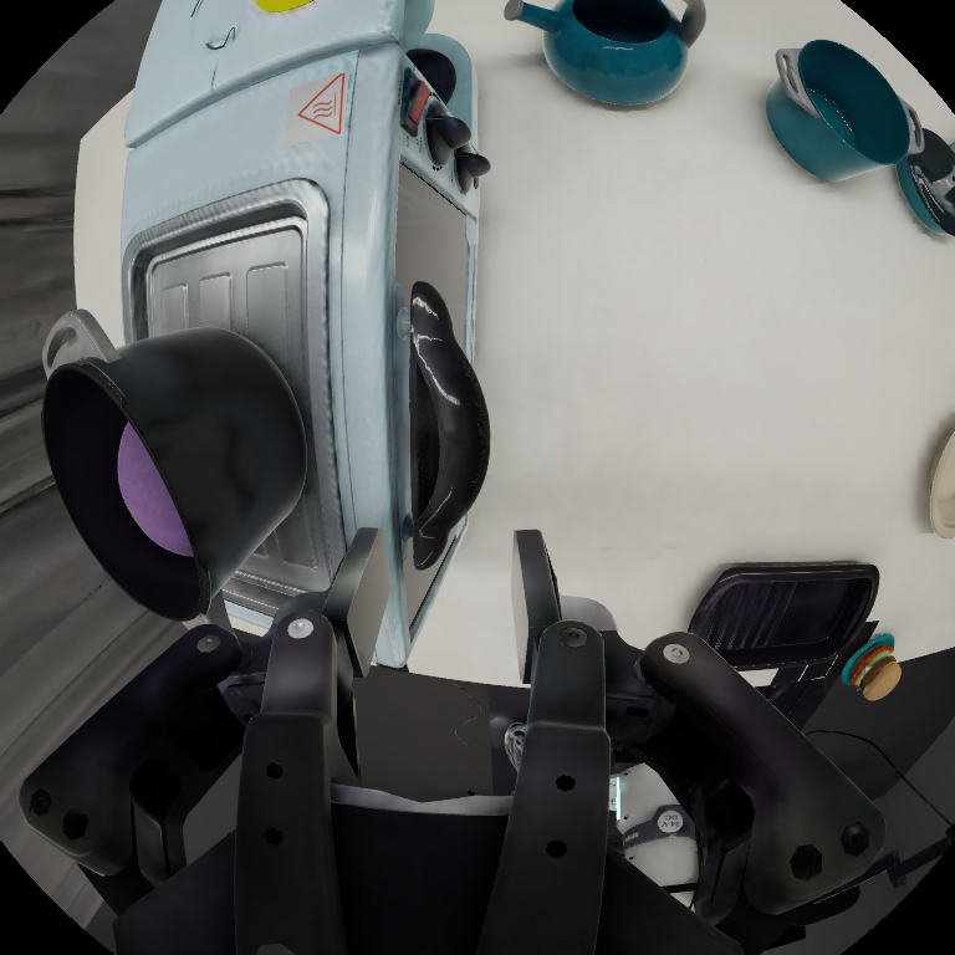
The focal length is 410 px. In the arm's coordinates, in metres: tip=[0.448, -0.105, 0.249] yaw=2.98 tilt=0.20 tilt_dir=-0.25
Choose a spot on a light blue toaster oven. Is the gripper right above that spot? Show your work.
Light blue toaster oven: pixel (256, 69)
Going straight down, the gripper lands at: (529, 387)
Gap right in the image ≈ -0.103 m
Gap up in the image ≈ 0.193 m
Image right, in the arm's axes = (cos(yaw), sin(yaw)) = (cos(2.98), sin(2.98)) = (-0.987, 0.161)
Image up, in the arm's axes = (-sin(yaw), cos(yaw)) = (-0.161, -0.987)
Move = gap right × image right + gap up × image up = -0.103 × (-0.987, 0.161) + 0.193 × (-0.161, -0.987) = (0.071, -0.207) m
Target = tip + move = (0.448, -0.105) + (0.071, -0.207) = (0.519, -0.312) m
Length of the move = √(0.071² + (-0.207)²) = 0.219 m
Lined up (within 0.02 m)? 0.219 ≥ 0.02, so no
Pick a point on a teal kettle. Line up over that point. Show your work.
Teal kettle: pixel (585, 51)
Going straight down, the gripper lands at: (529, 387)
Gap right in the image ≈ 0.044 m
Gap up in the image ≈ 0.275 m
Image right, in the arm's axes = (cos(yaw), sin(yaw)) = (cos(2.98), sin(2.98)) = (-0.987, 0.161)
Image up, in the arm's axes = (-sin(yaw), cos(yaw)) = (-0.161, -0.987)
Move = gap right × image right + gap up × image up = 0.044 × (-0.987, 0.161) + 0.275 × (-0.161, -0.987) = (-0.088, -0.264) m
Target = tip + move = (0.448, -0.105) + (-0.088, -0.264) = (0.360, -0.369) m
Length of the move = √((-0.088)² + (-0.264)²) = 0.278 m
Lined up to begin with (within 0.02 m)? 0.278 ≥ 0.02, so no
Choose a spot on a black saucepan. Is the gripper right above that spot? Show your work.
Black saucepan: pixel (251, 454)
Going straight down, the gripper lands at: (529, 387)
Gap right in the image ≈ -0.079 m
Gap up in the image ≈ 0.020 m (measured parallel to the ground, though from here the point appears below the landing spot)
Image right, in the arm's axes = (cos(yaw), sin(yaw)) = (cos(2.98), sin(2.98)) = (-0.987, 0.161)
Image up, in the arm's axes = (-sin(yaw), cos(yaw)) = (-0.161, -0.987)
Move = gap right × image right + gap up × image up = -0.079 × (-0.987, 0.161) + 0.020 × (-0.161, -0.987) = (0.075, -0.032) m
Target = tip + move = (0.448, -0.105) + (0.075, -0.032) = (0.523, -0.137) m
Length of the move = √(0.075² + (-0.032)²) = 0.082 m
Lined up (within 0.02 m)? 0.082 ≥ 0.02, so no
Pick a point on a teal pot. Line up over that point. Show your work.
Teal pot: pixel (790, 129)
Going straight down, the gripper lands at: (529, 387)
Gap right in the image ≈ 0.215 m
Gap up in the image ≈ 0.251 m
Image right, in the arm's axes = (cos(yaw), sin(yaw)) = (cos(2.98), sin(2.98)) = (-0.987, 0.161)
Image up, in the arm's axes = (-sin(yaw), cos(yaw)) = (-0.161, -0.987)
Move = gap right × image right + gap up × image up = 0.215 × (-0.987, 0.161) + 0.251 × (-0.161, -0.987) = (-0.253, -0.213) m
Target = tip + move = (0.448, -0.105) + (-0.253, -0.213) = (0.195, -0.318) m
Length of the move = √((-0.253)² + (-0.213)²) = 0.331 m
Lined up to begin with (within 0.02 m)? 0.331 ≥ 0.02, so no
